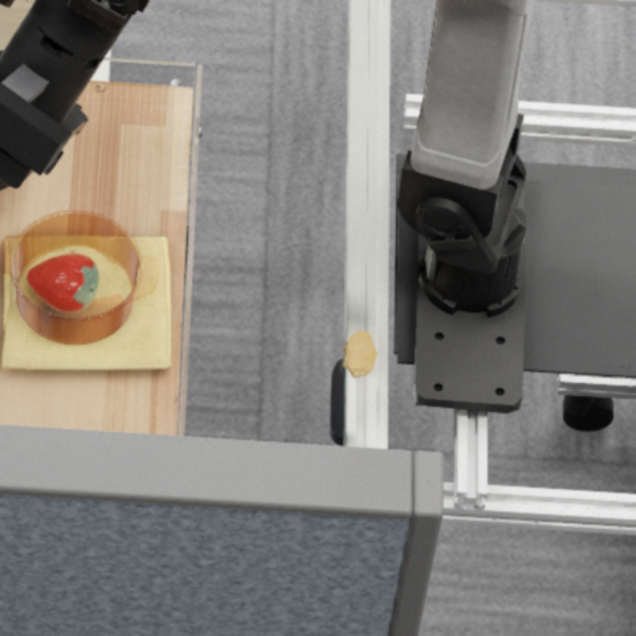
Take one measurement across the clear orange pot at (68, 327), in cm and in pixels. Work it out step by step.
Real span: about 9.0 cm
Opposite edges: (25, 228), (125, 323)
Apparent span = sqrt((125 - 25)^2 + (323 - 228)^2) = 138 px
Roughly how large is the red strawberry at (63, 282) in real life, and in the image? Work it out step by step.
Real span: about 4.2 cm
Opposite edges: (45, 301), (90, 257)
Apparent span = sqrt((90 - 45)^2 + (301 - 257)^2) = 63 px
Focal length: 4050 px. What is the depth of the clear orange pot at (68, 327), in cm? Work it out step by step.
Depth = focal length * real span / apparent span = 4050 * 9.0 / 138 = 264.1 cm
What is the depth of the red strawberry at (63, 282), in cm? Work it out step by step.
Depth = focal length * real span / apparent span = 4050 * 4.2 / 63 = 270.0 cm
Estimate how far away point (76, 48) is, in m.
2.55
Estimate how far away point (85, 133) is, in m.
2.75
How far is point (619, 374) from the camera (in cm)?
265.6
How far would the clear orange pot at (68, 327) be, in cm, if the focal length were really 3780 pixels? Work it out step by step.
Depth = focal length * real span / apparent span = 3780 * 9.0 / 138 = 246.5 cm
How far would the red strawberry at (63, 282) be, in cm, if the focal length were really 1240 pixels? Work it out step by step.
Depth = focal length * real span / apparent span = 1240 * 4.2 / 63 = 82.7 cm
